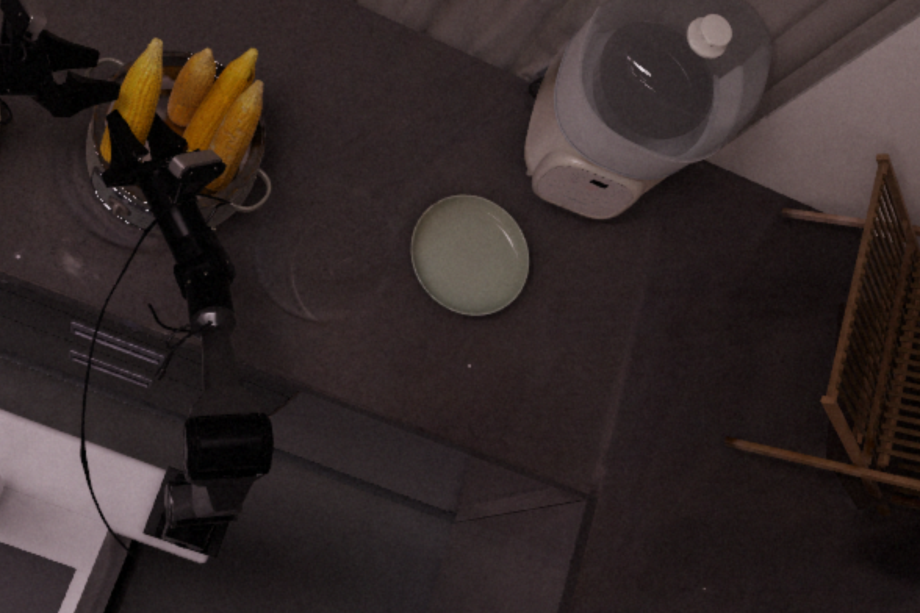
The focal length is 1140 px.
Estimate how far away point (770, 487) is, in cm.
185.7
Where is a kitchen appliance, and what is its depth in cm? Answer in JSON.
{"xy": [625, 64], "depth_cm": 157.9}
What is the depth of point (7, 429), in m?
1.637
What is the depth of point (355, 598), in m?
2.441
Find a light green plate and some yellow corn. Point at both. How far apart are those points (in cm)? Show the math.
Light green plate: at (473, 235), depth ≈ 183.7 cm
Yellow corn: at (146, 77), depth ≈ 142.1 cm
Offset across the image ≈ 48.0 cm
Depth offset = 183.7 - 142.1 = 41.6 cm
Total distance = √(offset across the image² + depth offset²) = √(48.0² + 41.6²) = 63.5 cm
